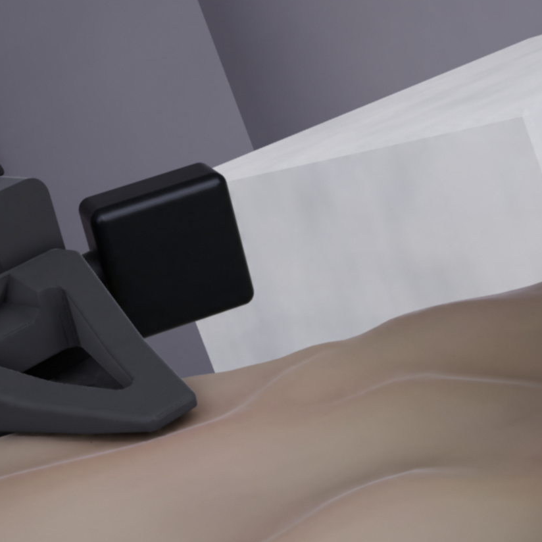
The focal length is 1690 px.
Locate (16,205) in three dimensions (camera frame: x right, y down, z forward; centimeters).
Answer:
(-6.5, -1.7, 42.8)

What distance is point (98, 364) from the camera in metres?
0.440

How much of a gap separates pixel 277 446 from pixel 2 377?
0.074 metres

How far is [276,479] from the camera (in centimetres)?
34.3

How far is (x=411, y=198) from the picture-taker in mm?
897

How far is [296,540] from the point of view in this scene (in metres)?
0.308

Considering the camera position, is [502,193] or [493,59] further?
[493,59]

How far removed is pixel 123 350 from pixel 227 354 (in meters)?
0.785

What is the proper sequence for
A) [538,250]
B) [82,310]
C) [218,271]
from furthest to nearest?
1. [538,250]
2. [218,271]
3. [82,310]

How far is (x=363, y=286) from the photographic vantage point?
97.8 centimetres

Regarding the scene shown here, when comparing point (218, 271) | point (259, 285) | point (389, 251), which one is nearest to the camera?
point (218, 271)

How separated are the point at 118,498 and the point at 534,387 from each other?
9.1 centimetres

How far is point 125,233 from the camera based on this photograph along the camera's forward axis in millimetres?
483

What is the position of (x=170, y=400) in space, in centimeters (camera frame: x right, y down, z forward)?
(-2.2, 2.9, 37.3)

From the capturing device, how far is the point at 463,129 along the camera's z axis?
2.729 ft

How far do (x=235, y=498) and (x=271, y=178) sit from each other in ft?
2.271

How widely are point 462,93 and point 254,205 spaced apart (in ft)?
0.481

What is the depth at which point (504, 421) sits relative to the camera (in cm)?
34.6

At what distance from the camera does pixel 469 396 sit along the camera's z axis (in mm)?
353

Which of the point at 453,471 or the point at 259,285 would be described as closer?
the point at 453,471

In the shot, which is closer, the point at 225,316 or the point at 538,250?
the point at 538,250

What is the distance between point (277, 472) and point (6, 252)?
0.383 feet

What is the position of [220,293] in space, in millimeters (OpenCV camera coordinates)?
(-15, 6, 496)
